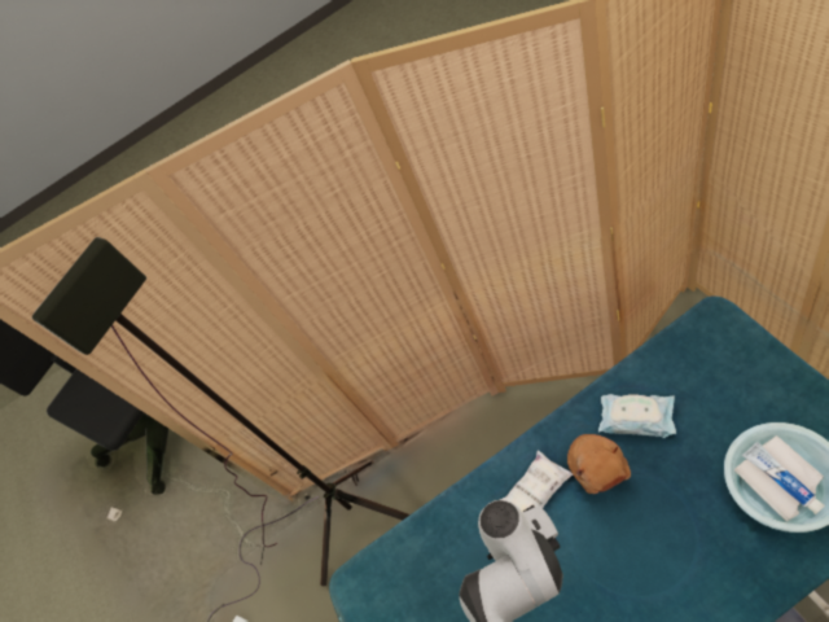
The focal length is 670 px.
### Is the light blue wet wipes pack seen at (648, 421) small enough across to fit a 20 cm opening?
Yes.

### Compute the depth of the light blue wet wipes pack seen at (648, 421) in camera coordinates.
177 cm.

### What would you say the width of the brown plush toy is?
14 cm.

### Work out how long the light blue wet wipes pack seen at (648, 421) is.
18 cm.

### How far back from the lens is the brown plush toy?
167 cm.

